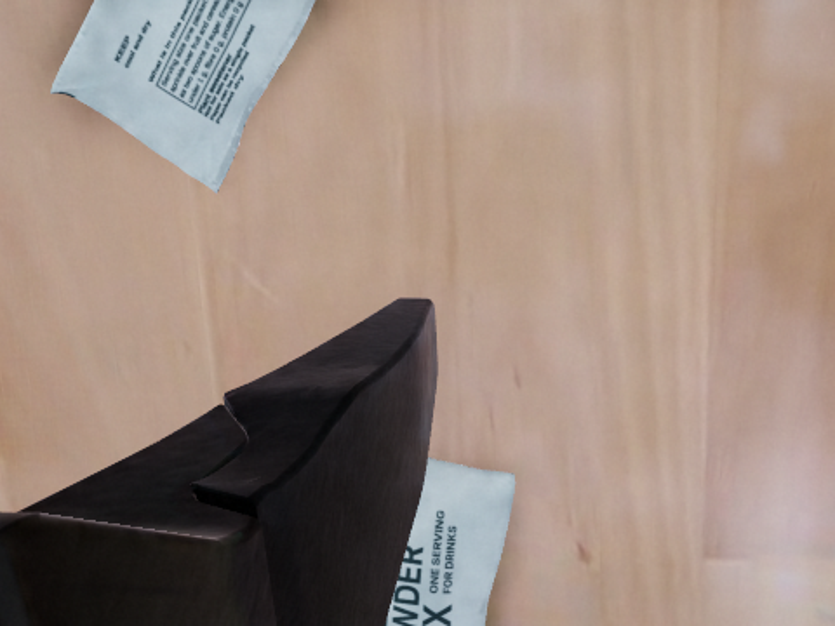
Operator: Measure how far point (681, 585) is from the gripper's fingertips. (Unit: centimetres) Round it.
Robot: 9
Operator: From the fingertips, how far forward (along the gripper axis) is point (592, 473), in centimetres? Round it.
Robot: 5
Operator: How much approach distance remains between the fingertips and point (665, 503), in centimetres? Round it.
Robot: 5
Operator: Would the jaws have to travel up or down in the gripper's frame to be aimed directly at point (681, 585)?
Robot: down
